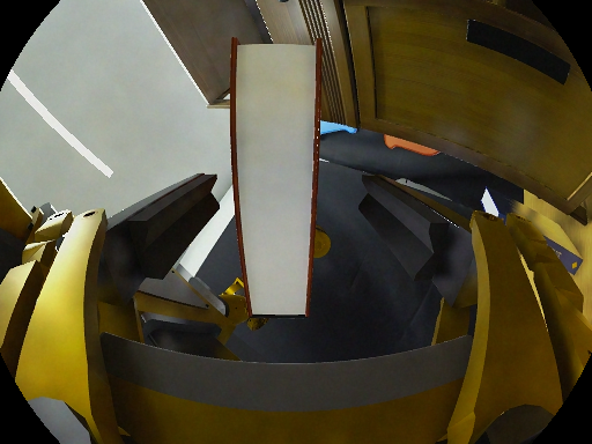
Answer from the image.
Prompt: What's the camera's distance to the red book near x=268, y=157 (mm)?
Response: It's roughly 98 millimeters from the lens.

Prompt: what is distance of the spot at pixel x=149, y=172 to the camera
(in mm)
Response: 1465 millimeters, roughly.

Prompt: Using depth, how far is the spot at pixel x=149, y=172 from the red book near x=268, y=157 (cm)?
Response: approx 181.6 centimeters

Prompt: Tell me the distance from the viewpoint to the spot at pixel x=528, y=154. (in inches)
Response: 8.0 inches, roughly.

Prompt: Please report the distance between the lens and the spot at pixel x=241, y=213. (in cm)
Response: It's roughly 10.8 centimeters from the lens.

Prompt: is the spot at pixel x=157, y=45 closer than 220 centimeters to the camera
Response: Yes

